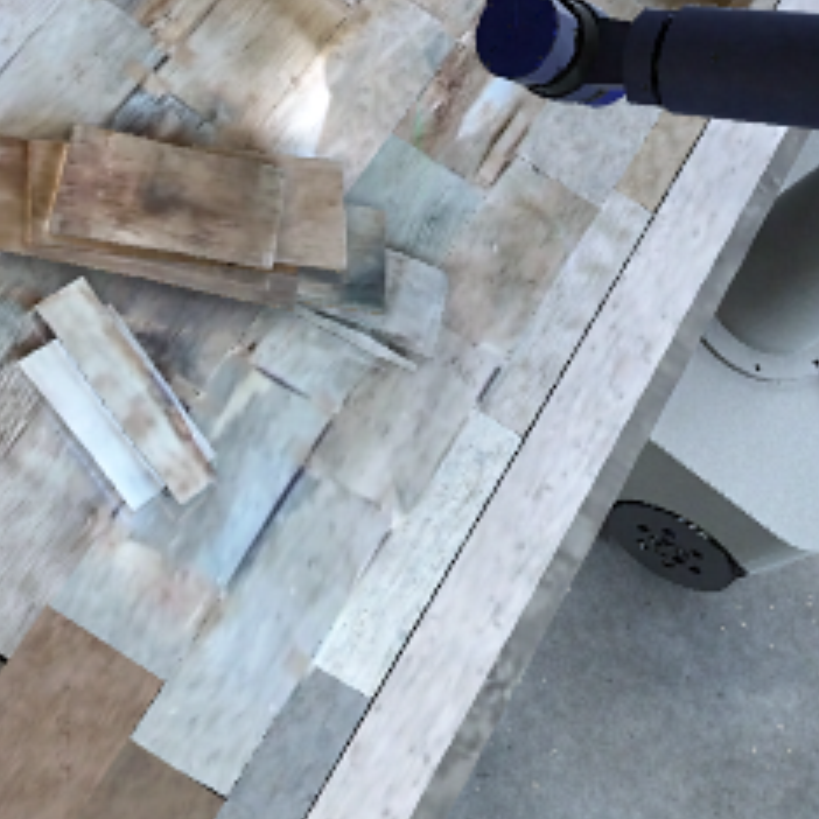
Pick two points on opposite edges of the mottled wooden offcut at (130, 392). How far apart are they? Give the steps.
Real size ≈ 19.4 cm
Edges: (56, 290), (201, 489)
Apparent size = √((201 − 56)² + (489 − 290)²) = 246 px
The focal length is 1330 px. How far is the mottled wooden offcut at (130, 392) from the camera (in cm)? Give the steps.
Distance from the camera = focal length × real size / apparent size = 1330 × 19.4 / 246 = 104.9 cm
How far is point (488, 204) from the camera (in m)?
1.158
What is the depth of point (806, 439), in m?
1.677
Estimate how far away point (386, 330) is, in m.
1.095
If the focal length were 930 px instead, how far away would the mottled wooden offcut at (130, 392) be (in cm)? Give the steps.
Distance from the camera = focal length × real size / apparent size = 930 × 19.4 / 246 = 73.3 cm
